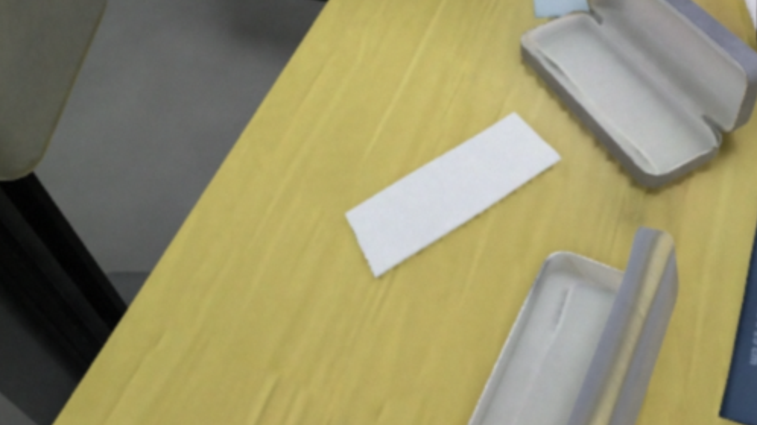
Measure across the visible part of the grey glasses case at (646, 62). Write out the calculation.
True span ≈ 10.5 cm
Edge pixels: (591, 130), (695, 3)
Apparent span = sqrt((695 - 591)^2 + (130 - 3)^2) = 164 px
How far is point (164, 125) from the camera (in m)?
1.606
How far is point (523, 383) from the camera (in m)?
0.452
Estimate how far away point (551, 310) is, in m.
0.479
